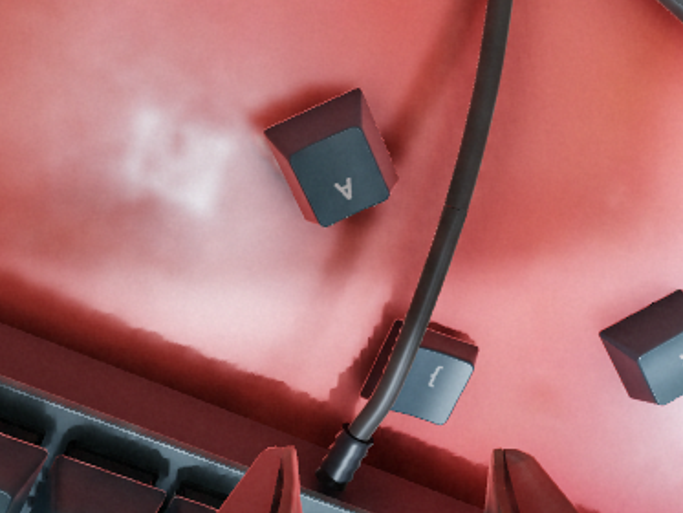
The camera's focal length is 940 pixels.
What distance is there between the black keyboard cable near (436, 266) and pixel (35, 229)?
Options: 10.7cm | 6.9cm
Answer: 6.9cm
Give me the range from the camera to the black keyboard cable near (436, 266).
Options: 15.5cm | 3.0cm | 5.2cm | 9.0cm
Answer: 15.5cm
Along the viewing direction, how far away is pixel (35, 229)?
Options: 16.4cm | 35.0cm | 74.8cm
Answer: 16.4cm
distance the loose black keycap near (332, 184) and pixel (671, 209)
Options: 6.5cm | 3.9cm
Answer: 6.5cm
Kindly provide the distance between pixel (394, 132) and pixel (266, 284).
Options: 10.4cm | 2.1cm | 6.1cm | 3.6cm
Answer: 3.6cm
Distance of pixel (61, 270) from the lens?
Options: 16.7cm | 7.8cm | 35.7cm
Answer: 16.7cm
Work out how far the loose black keycap near (332, 184) is from the camera's viewpoint.
Options: 31.3cm | 15.6cm | 62.6cm
Answer: 15.6cm
Range to pixel (266, 284)?
Options: 57.1cm | 17.1cm | 31.3cm | 9.4cm
Answer: 17.1cm
